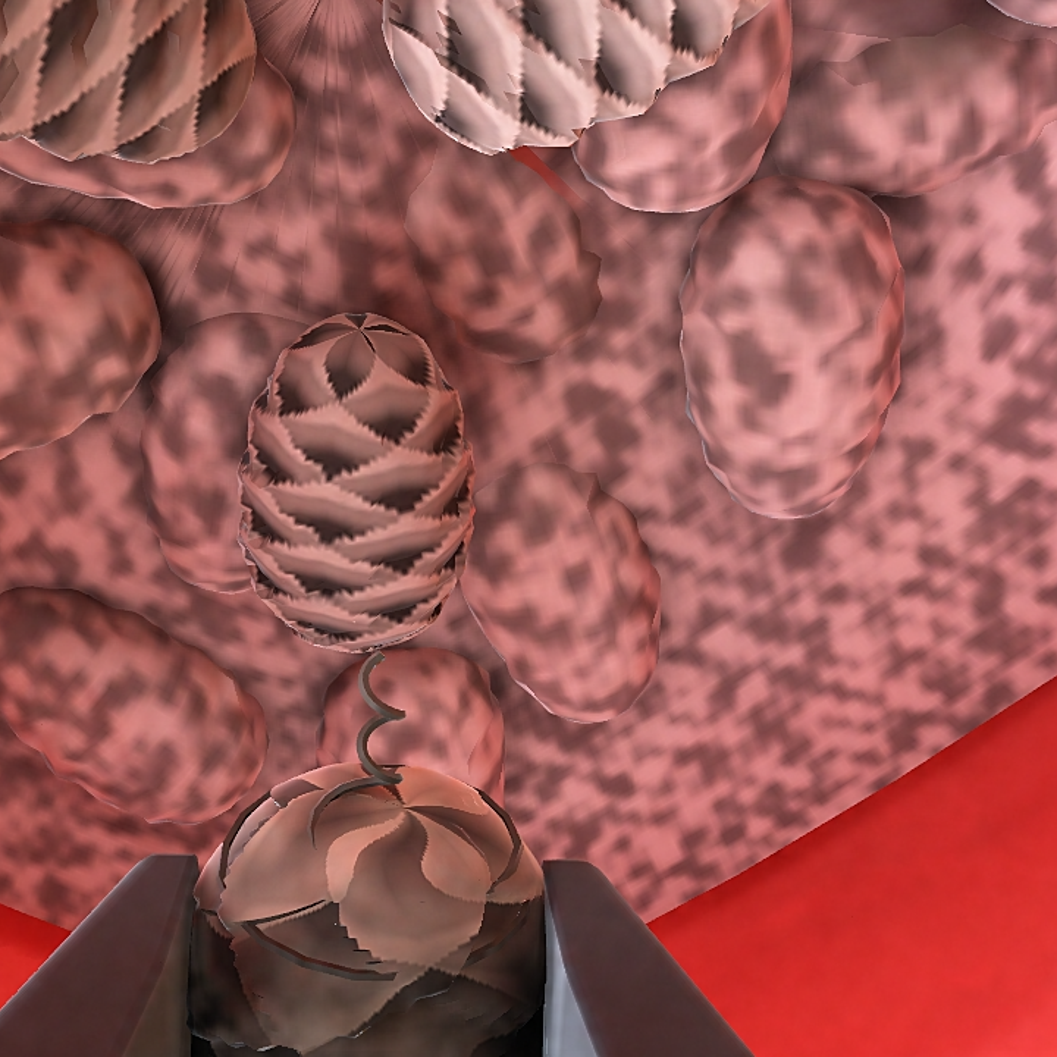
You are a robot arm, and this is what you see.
The pine cone located at x=342, y=452, length end to end?
(A) 3.4 cm
(B) 6.0 cm
(A) 3.4 cm
I need the width of the pine cone located at x=342, y=452.
(A) 10.4 cm
(B) 4.9 cm
(C) 2.3 cm
(C) 2.3 cm
How far off is the pine cone located at x=342, y=452 from whoever took this picture?
(A) 18.7 cm
(B) 27.0 cm
(C) 39.0 cm
(A) 18.7 cm
